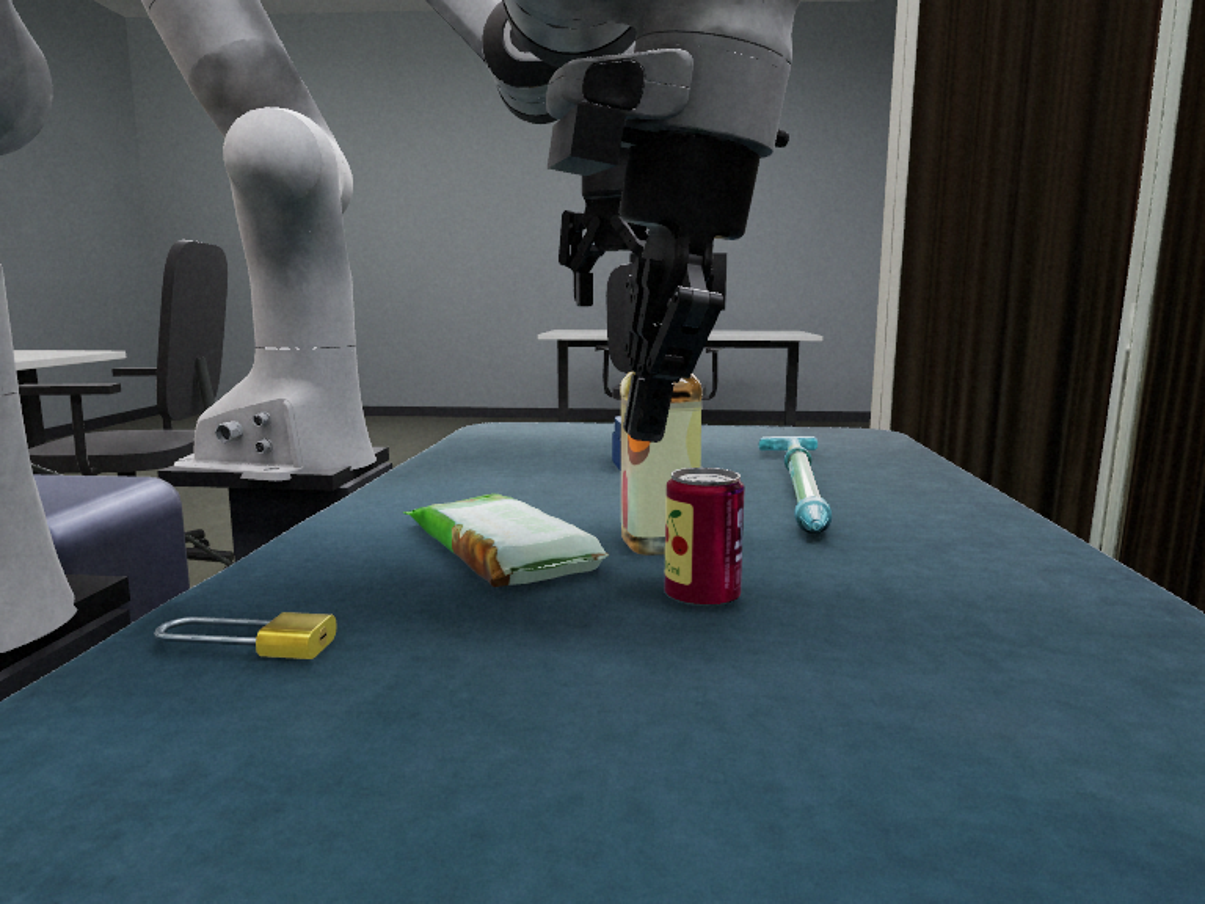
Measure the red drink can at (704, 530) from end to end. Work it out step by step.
Actual size ≈ 9.7 cm
Edges: (703, 605), (705, 467)
Size in pixels = √((705 - 703)² + (605 - 467)²) = 138 px
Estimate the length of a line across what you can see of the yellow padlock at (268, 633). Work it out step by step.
Actual size ≈ 10.5 cm
Edges: (157, 628), (333, 637)
Size in pixels = √((333 - 157)² + (637 - 628)²) = 176 px
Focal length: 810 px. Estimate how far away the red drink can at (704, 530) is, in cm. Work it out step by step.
Distance from the camera = focal length × actual size / size in pixels = 810 × 9.7 / 138 = 56.9 cm
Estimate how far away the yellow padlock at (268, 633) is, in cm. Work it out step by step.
Distance from the camera = focal length × actual size / size in pixels = 810 × 10.5 / 176 = 48.3 cm
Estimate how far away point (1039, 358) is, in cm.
136.9
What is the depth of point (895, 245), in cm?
159.0
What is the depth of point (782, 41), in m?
0.426
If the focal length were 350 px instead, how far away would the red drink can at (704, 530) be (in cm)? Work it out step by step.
Distance from the camera = focal length × actual size / size in pixels = 350 × 9.7 / 138 = 24.6 cm
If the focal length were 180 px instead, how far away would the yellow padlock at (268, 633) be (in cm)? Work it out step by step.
Distance from the camera = focal length × actual size / size in pixels = 180 × 10.5 / 176 = 10.7 cm
